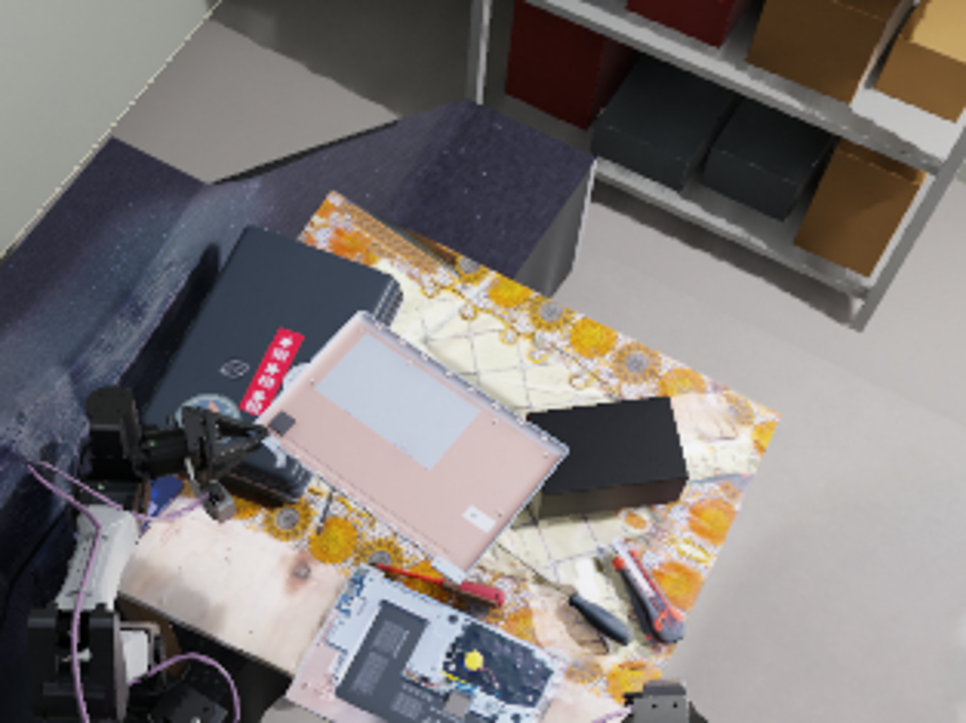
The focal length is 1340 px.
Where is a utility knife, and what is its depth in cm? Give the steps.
Location: (669, 629)
Opposite edges: (618, 538), (676, 642)
Size in pixels = sqrt((676 - 618)**2 + (642 - 538)**2) = 119 px
Actual size ~ 16.3 cm
Distance = focal length * actual size / size in pixels = 1340 * 16.3 / 119 = 183.5 cm
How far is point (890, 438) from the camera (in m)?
2.888
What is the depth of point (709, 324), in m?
3.029
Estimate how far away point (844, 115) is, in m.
2.584
